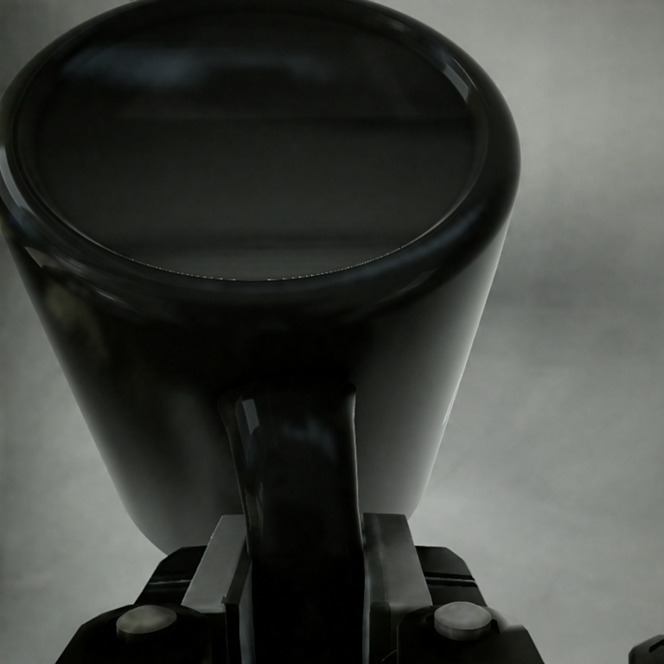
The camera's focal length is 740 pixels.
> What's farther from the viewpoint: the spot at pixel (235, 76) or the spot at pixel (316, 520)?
As for the spot at pixel (235, 76) and the spot at pixel (316, 520), the farther away is the spot at pixel (235, 76).
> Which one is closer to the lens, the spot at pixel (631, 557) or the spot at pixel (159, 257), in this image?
For the spot at pixel (631, 557) versus the spot at pixel (159, 257), closer to the camera is the spot at pixel (159, 257).
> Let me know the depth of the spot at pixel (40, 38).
Looking through the camera, the spot at pixel (40, 38) is about 20.5 centimetres away.
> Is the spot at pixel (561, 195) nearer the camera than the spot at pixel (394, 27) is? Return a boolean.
false
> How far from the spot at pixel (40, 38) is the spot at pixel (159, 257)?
Taking depth into account, the spot at pixel (159, 257) and the spot at pixel (40, 38) are 14.0 centimetres apart.
